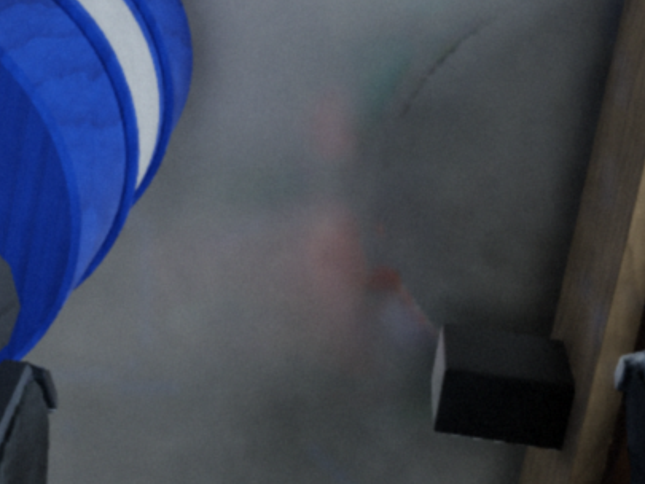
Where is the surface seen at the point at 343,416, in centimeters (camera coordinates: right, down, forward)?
(0.5, 3.8, 26.4)

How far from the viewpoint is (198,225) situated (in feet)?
0.816

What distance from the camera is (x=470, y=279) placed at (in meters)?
0.249

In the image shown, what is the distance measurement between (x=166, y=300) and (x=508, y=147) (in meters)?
0.079

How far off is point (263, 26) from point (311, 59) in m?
0.011

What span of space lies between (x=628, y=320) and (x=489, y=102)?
0.055 m

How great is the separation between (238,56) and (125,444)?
0.093 m

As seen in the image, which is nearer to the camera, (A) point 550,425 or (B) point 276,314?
(A) point 550,425

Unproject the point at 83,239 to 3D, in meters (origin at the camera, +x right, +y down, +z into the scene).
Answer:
(-0.031, 0.000, 0.158)

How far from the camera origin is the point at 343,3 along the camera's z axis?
0.753 feet

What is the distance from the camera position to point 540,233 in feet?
0.802

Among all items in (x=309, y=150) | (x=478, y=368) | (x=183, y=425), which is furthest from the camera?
(x=183, y=425)

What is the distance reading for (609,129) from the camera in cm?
22.1

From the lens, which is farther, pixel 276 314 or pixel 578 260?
pixel 276 314

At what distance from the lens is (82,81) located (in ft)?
0.536

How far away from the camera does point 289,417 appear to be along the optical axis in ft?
0.868

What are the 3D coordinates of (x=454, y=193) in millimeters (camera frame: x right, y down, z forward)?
(27, -10, 243)

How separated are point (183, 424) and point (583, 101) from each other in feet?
0.364

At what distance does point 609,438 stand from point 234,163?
0.296ft

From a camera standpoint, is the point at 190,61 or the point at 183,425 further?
the point at 183,425

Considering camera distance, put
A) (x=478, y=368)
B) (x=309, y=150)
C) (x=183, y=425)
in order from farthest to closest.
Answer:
(x=183, y=425), (x=309, y=150), (x=478, y=368)

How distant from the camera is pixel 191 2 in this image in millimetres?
231

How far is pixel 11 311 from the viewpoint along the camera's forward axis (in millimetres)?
159
